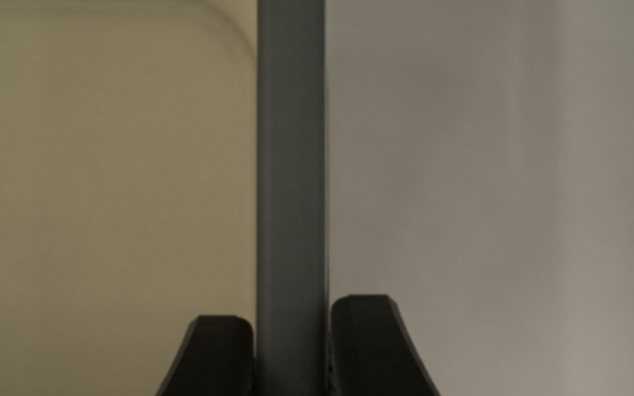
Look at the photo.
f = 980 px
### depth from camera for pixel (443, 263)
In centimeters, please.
31.1 centimeters, roughly.

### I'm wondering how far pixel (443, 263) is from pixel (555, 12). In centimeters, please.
8.9 centimeters

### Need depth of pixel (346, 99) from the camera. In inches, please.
12.4 inches from the camera.

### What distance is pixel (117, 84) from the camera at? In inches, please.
It's roughly 12.2 inches from the lens.

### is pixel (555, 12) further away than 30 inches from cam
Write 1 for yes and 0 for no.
0

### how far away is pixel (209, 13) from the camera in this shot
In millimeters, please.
The camera is 311 millimeters from pixel (209, 13).

